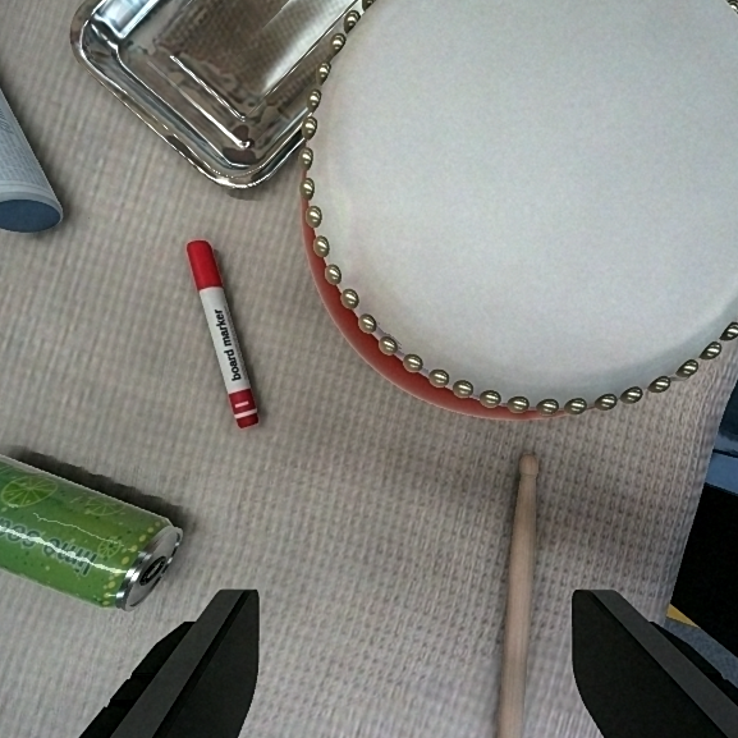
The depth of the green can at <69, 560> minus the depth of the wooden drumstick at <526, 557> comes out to -1.3 in.
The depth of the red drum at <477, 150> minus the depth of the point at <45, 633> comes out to -5.6 in.
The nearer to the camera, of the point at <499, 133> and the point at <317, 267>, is the point at <499, 133>.
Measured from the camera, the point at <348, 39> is 5.4 in away.
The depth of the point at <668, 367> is 5.3 in.
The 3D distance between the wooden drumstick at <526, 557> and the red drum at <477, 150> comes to 10.4 in.
